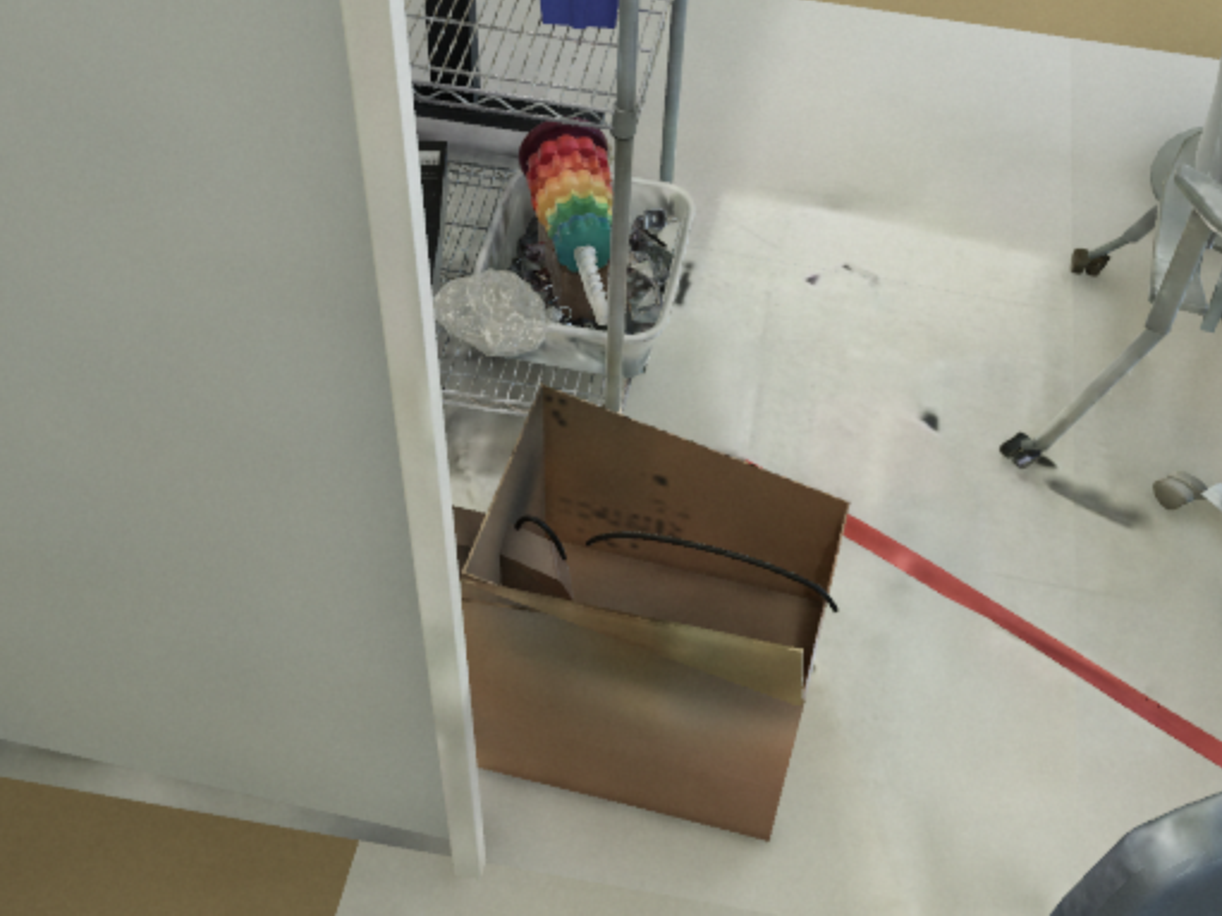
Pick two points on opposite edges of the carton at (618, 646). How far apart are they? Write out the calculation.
True size ~ 50.8 cm
Opposite edges: (575, 791), (681, 438)
Size in pixels = sqrt((681 - 575)**2 + (791 - 438)**2) = 369 px
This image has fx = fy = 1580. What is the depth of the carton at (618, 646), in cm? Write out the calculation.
Distance = focal length * true size / size in pixels = 1580 * 50.8 / 369 = 217.5 cm
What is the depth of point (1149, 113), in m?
3.23
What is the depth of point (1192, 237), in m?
2.15
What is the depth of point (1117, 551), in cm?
248.7
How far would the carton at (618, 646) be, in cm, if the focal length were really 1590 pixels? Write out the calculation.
Distance = focal length * true size / size in pixels = 1590 * 50.8 / 369 = 218.9 cm
